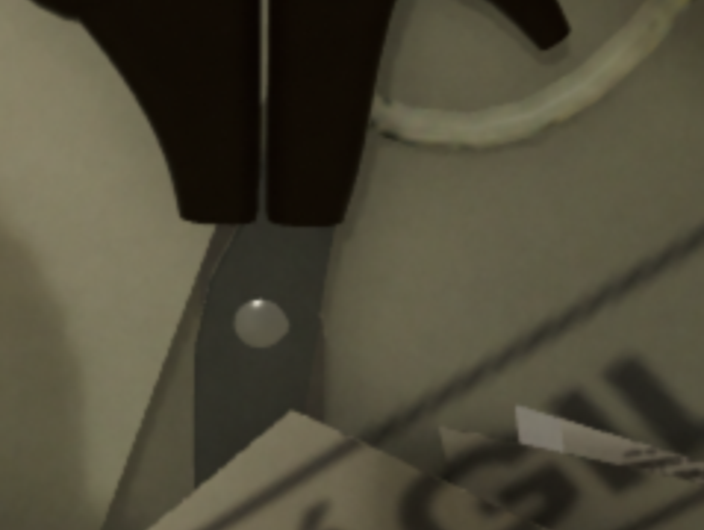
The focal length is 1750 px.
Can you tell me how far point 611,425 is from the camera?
204 millimetres

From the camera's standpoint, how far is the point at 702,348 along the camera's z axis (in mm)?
201

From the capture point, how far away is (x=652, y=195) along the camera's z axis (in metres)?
0.194

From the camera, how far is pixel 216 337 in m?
0.192

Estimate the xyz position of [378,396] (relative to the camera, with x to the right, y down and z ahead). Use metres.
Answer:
(0.003, 0.015, 0.203)

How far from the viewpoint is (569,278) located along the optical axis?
19.8 centimetres

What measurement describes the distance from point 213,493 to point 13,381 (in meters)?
0.026

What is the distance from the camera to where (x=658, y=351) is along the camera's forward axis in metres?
0.201

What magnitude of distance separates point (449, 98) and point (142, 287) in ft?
0.128

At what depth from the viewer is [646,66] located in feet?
0.620

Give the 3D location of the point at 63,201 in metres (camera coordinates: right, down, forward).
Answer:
(-0.031, -0.007, 0.187)

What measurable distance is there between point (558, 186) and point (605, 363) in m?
0.022

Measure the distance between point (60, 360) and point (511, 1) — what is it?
63 millimetres

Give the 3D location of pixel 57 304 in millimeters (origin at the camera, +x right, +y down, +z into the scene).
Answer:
(-32, 4, 192)

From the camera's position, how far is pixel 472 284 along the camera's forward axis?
0.649ft

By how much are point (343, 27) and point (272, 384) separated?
0.042 metres

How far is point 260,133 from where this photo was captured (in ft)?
0.602
